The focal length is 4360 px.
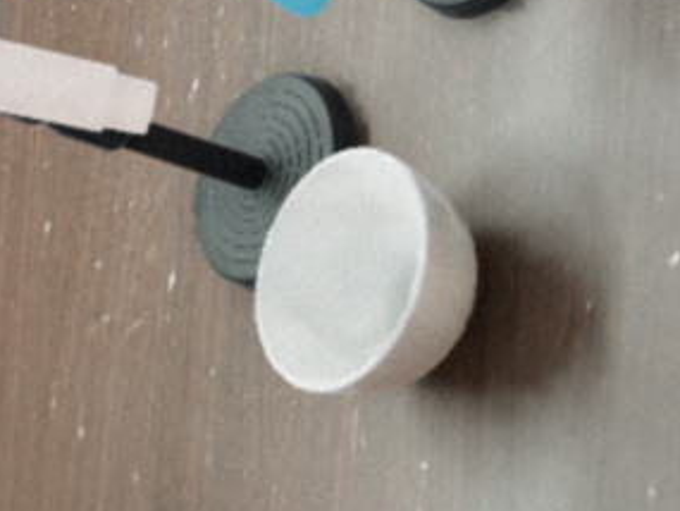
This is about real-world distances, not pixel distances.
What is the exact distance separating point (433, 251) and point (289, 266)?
0.358 ft

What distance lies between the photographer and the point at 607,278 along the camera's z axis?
6.523 feet

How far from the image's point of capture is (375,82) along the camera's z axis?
7.038 ft

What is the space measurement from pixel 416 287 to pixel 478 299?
0.072m

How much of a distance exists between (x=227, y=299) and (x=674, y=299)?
1.032 ft

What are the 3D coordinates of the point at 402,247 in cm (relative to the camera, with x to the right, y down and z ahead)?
(3.0, -0.4, 208.0)

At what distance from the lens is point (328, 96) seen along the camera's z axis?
2.150 m

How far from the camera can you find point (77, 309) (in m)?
2.284

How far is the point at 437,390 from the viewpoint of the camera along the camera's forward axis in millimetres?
2056

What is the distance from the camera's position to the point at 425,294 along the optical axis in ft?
6.526

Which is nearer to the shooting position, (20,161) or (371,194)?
(371,194)

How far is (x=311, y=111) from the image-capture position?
7.058ft

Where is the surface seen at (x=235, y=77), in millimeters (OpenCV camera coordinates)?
(-54, -91, 2231)

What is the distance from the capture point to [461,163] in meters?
2.083

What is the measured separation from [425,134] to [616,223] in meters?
0.149

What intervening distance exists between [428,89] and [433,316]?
159 mm

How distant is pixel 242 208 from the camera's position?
217.0cm

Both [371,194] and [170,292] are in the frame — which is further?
[170,292]

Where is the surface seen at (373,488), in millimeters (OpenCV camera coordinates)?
(16, 110, 2074)

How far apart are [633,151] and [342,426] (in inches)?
8.41

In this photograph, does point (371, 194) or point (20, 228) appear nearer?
point (371, 194)
